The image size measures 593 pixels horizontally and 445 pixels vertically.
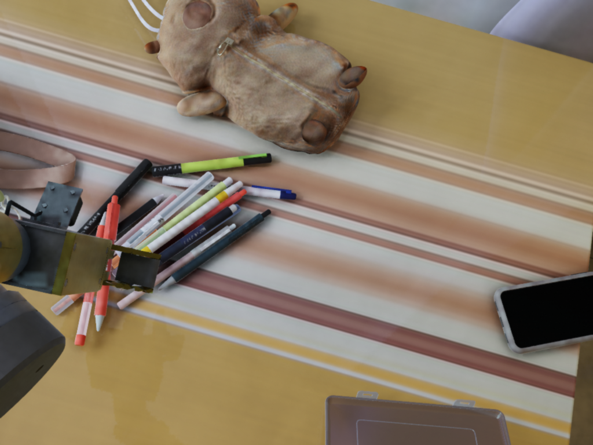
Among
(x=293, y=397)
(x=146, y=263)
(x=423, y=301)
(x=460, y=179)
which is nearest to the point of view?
(x=146, y=263)

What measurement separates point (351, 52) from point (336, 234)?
0.251 metres

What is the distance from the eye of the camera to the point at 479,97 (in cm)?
83.2

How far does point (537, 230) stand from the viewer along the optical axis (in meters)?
0.770

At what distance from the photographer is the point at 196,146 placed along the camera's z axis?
30.25 inches

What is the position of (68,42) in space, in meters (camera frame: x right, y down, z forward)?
(-0.280, -0.221, 0.805)

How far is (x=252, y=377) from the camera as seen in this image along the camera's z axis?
67.6 centimetres

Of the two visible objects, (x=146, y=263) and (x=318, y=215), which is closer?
(x=146, y=263)

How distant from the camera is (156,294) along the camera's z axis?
69.8 centimetres

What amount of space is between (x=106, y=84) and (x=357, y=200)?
1.082 ft

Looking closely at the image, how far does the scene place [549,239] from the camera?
30.22 inches

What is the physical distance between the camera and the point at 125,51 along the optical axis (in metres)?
0.807

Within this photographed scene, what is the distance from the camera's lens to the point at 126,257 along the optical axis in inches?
21.21

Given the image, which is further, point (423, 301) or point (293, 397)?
point (423, 301)

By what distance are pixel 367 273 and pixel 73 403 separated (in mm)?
333

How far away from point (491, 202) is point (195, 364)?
1.279ft

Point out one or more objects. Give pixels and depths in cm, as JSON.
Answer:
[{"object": "pale pink backpack", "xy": [15, 179], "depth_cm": 72.5}, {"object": "black phone", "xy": [531, 321], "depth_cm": 71.6}, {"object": "pale pink pen", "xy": [186, 259], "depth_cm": 70.7}, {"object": "red pen", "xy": [88, 298], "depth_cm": 67.1}, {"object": "brown plush animal", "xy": [261, 86], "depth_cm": 74.4}, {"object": "clear grey pen", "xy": [148, 229], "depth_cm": 70.1}]

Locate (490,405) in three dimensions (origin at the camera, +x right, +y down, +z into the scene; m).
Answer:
(0.203, 0.192, 0.688)
